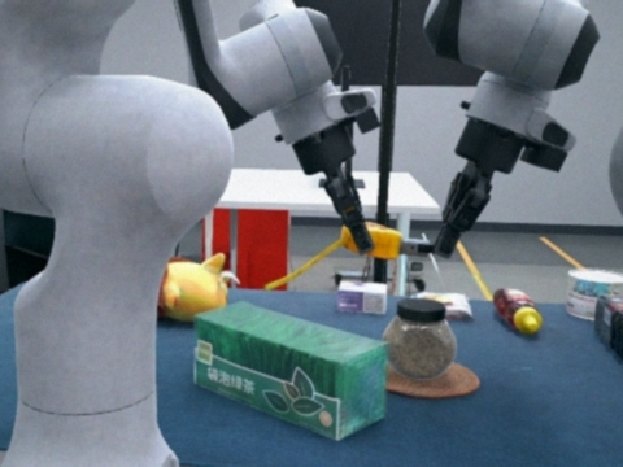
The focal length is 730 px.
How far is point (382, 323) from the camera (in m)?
1.239
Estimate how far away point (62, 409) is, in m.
0.540
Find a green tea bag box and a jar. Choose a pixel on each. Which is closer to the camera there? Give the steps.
Green tea bag box: pixel (297, 391), depth ≈ 84.8 cm
Jar: pixel (430, 349), depth ≈ 96.2 cm
Compare the depths: 84.8 < 96.2
Closer: green tea bag box
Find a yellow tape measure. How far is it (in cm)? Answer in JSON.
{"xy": [387, 248], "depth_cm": 94.7}
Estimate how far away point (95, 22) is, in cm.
52.4
